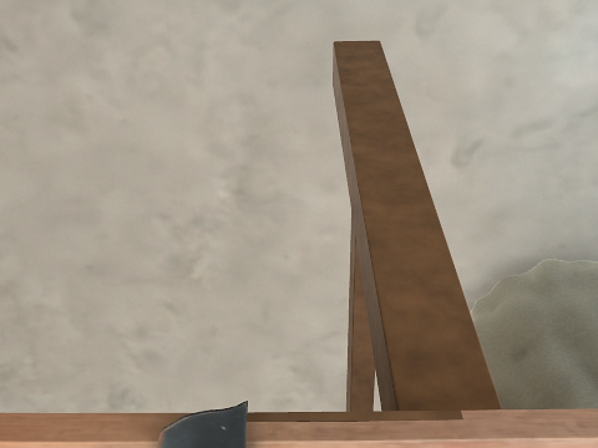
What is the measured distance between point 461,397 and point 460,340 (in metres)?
0.051

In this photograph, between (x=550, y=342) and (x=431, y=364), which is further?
(x=550, y=342)

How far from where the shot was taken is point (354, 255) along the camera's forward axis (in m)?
0.914

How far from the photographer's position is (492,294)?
1144mm

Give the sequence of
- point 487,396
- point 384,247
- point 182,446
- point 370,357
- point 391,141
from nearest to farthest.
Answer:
point 182,446, point 487,396, point 384,247, point 391,141, point 370,357

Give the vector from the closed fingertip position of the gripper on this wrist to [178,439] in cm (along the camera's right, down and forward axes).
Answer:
(-4.9, 6.7, 24.6)

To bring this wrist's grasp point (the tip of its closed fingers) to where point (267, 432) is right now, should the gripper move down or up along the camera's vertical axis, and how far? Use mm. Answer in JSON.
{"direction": "down", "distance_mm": 65}

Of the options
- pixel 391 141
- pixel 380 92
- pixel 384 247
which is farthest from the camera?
pixel 380 92

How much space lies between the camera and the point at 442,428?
0.373 m

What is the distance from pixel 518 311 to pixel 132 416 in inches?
29.63

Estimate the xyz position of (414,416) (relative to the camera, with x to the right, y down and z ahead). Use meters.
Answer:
(0.051, 0.086, 0.380)

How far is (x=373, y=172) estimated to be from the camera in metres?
0.702

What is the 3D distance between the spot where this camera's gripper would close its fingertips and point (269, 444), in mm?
260

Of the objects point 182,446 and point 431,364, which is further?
point 431,364

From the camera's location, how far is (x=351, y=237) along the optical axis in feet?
3.102

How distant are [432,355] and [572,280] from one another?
634 millimetres

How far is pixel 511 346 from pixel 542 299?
74mm

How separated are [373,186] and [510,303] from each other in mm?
467

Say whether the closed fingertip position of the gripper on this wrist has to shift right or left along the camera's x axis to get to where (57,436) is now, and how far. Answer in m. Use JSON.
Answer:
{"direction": "left", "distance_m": 0.103}

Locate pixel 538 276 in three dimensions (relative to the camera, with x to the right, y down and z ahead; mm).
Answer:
(306, 68, 1095)

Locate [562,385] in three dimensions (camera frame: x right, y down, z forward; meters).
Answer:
(0.284, 0.174, 0.924)

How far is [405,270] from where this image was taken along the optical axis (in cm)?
57.2

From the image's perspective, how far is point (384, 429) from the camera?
37.3 cm

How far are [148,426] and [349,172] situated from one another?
17.30 inches

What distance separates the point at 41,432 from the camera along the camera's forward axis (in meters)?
0.370

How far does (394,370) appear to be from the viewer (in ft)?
1.581

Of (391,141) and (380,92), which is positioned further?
(380,92)
